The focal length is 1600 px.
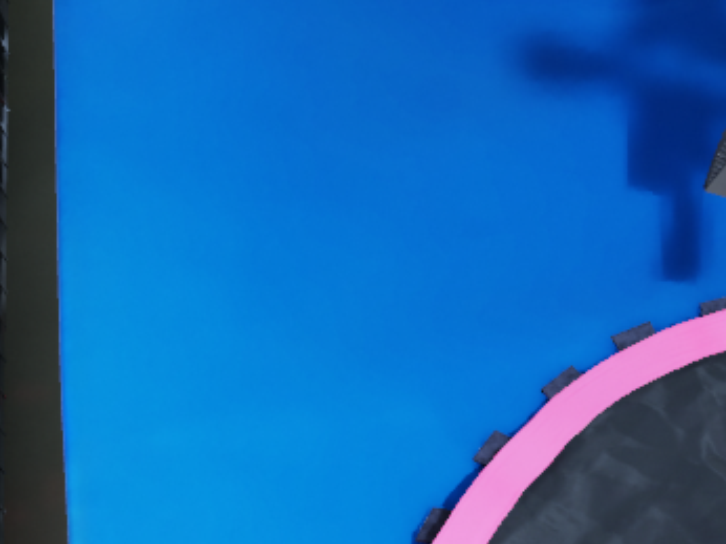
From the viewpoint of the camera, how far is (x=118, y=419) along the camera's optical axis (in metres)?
1.47

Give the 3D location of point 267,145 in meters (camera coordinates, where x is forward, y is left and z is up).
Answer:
(1.615, 0.096, 0.127)

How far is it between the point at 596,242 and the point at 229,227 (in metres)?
0.35

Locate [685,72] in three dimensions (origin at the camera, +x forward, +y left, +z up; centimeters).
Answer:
(157.7, -31.2, 19.4)

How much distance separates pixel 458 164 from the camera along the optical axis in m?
1.56

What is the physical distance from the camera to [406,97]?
161.9 cm

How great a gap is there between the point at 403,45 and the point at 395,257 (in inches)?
10.38

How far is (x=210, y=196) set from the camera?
62.66 inches

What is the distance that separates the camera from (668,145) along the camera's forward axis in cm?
153.3

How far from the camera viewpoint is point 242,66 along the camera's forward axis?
168.1 centimetres

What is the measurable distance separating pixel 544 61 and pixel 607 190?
0.17m

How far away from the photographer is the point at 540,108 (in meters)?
1.58

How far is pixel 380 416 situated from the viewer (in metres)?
1.42

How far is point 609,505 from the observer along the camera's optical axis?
4.381 feet

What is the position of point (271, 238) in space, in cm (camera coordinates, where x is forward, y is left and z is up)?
(155.0, 8.8, 3.3)

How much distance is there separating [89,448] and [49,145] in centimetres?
126.0
